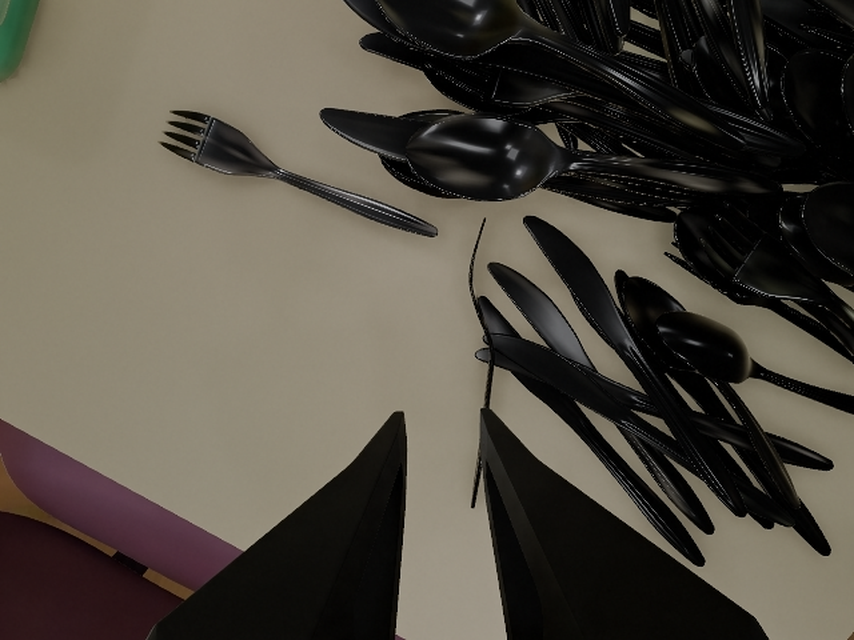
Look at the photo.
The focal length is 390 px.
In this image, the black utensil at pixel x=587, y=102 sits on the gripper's right.
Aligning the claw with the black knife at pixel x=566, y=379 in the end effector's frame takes 0.06m to the right and 0.03m down.
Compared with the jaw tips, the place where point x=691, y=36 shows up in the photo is higher.
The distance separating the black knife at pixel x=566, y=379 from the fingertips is 0.10m.
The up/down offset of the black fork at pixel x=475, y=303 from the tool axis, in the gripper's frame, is 0.01m up.
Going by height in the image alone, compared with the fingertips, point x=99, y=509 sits lower.
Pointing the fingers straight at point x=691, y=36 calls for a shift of 0.10m to the right and 0.11m up.
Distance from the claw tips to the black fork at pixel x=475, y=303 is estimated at 0.07m.
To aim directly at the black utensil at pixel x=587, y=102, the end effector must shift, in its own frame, up.
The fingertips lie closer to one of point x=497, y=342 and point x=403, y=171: point x=497, y=342.
